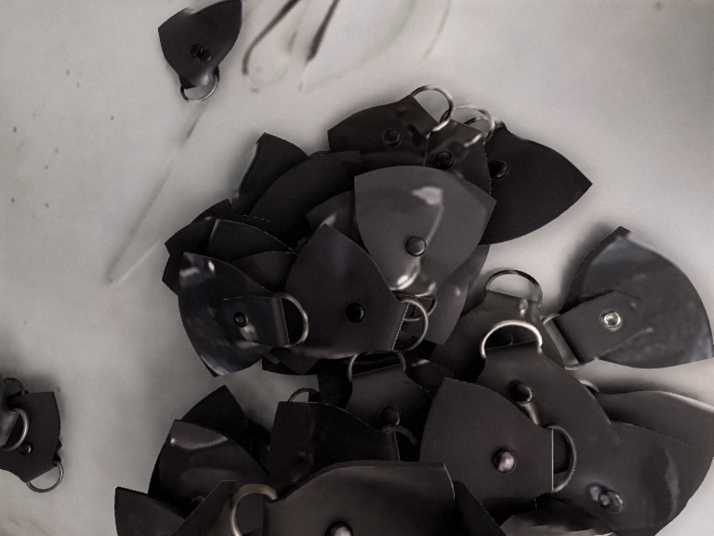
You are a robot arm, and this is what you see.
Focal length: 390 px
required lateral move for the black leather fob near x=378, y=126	right
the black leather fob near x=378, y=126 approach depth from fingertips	106 mm
